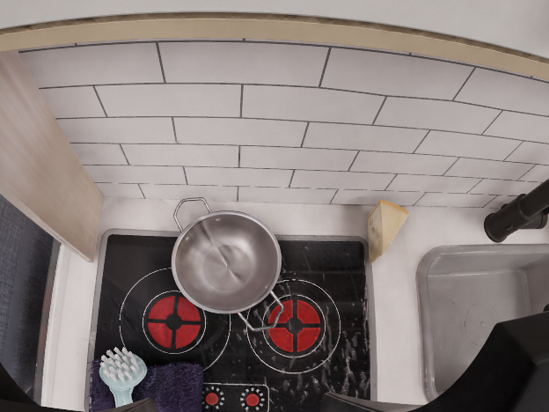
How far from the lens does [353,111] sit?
0.269m

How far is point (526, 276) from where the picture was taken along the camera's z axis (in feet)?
1.562

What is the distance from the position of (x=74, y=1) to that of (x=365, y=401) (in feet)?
0.519

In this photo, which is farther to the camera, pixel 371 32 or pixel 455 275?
pixel 455 275

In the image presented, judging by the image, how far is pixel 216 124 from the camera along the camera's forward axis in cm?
28.1

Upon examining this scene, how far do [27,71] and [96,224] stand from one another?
0.201 m

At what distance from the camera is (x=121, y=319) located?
0.345m

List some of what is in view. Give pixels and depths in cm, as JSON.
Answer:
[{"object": "yellow cheese", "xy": [379, 239], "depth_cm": 37.2}, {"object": "silver metal container", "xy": [235, 250], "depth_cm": 38.3}, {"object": "light blue brush", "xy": [127, 368], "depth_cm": 29.5}]

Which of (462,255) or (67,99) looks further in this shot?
(462,255)

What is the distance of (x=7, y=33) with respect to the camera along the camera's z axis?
0.358ft

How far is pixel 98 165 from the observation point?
1.080ft

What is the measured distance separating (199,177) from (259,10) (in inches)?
10.03

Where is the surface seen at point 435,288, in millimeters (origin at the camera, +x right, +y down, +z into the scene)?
(204, 103, 461)

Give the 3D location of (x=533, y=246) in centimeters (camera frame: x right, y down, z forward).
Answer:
(32.8, 5.1, 42.0)

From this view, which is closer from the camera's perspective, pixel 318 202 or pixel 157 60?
pixel 157 60

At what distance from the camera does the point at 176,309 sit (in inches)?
13.98

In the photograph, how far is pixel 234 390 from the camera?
1.088 ft

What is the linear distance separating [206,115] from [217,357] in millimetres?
217
